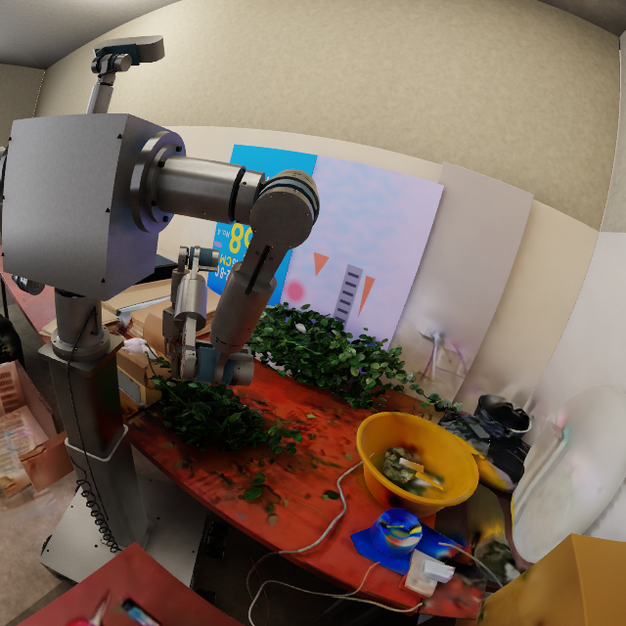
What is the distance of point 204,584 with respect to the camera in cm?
94.8

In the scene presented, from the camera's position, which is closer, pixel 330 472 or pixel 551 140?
pixel 330 472

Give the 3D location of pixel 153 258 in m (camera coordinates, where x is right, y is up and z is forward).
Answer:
(-0.310, 0.105, 0.546)

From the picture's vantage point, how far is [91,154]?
0.322 meters

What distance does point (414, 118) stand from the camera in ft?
3.655

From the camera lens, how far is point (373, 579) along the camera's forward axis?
526 millimetres

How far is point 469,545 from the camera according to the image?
624 millimetres

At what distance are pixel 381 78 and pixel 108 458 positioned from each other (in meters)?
1.697

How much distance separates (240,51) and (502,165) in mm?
1511

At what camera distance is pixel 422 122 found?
43.56 inches

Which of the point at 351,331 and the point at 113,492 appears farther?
the point at 351,331

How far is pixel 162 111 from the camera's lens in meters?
1.601

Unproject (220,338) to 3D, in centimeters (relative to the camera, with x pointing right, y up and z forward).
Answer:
(-15.1, -4.2, 49.6)

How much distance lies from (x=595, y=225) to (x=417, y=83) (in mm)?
985

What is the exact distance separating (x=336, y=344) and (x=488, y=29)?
1.611 metres

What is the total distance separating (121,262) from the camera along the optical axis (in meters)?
0.427

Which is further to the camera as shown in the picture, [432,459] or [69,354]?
[432,459]
